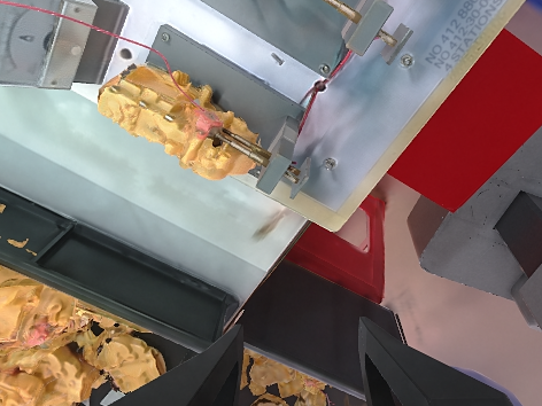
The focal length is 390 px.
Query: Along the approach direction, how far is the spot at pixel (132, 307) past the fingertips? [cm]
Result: It's 20.2 cm.
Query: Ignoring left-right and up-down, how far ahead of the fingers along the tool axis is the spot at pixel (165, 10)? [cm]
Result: Estimated 15.6 cm.
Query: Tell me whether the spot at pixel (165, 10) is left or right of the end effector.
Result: The answer is left.
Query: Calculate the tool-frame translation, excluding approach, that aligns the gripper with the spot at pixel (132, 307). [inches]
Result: You'd move 6.4 in to the left and 4.8 in down.
